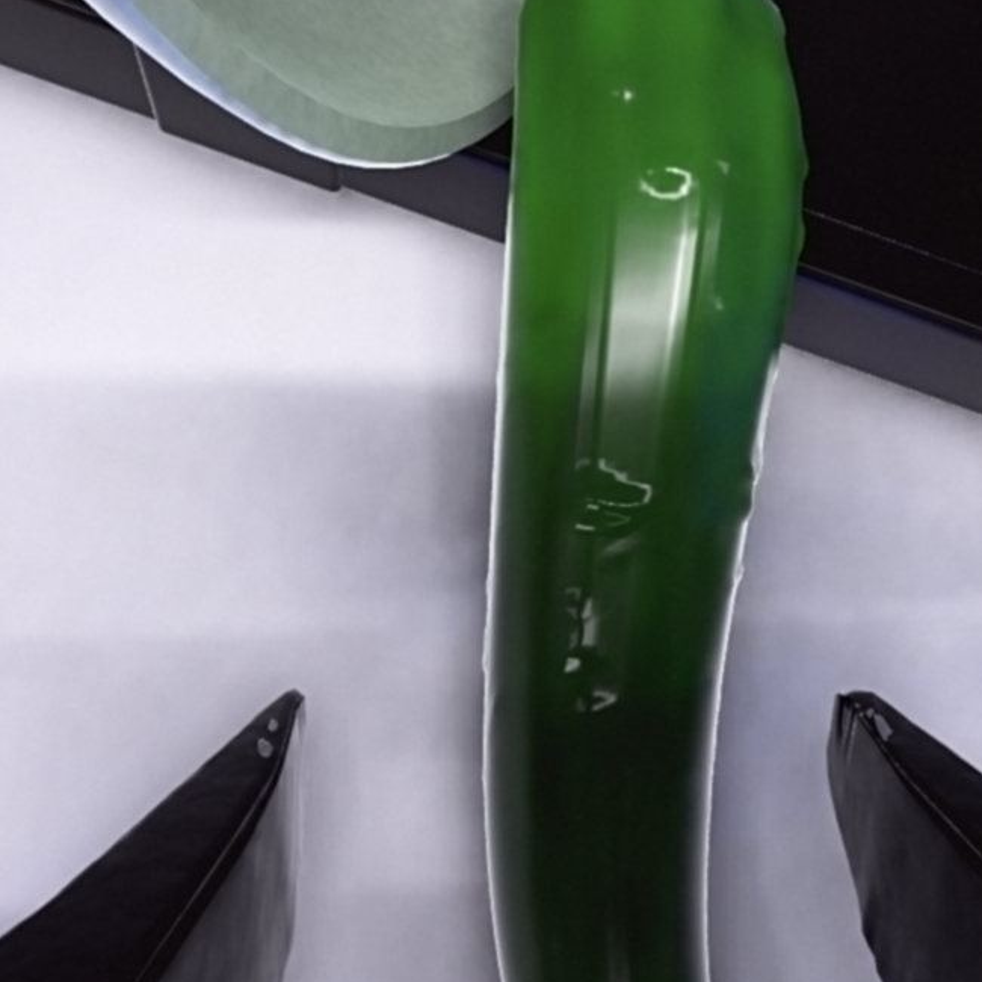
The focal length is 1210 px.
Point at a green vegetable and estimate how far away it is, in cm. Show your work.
Position in the image: (665, 386)
Endpoints: (489, 543), (741, 553)
Span in the image = √((741 - 489)² + (553 - 543)²) = 252 px
True span ≈ 2.6 cm
Distance = focal length · true span / span in the image = 1210 · 2.6 / 252 = 12.5 cm
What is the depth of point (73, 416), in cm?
15.2
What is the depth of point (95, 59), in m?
0.150
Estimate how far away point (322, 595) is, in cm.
15.0
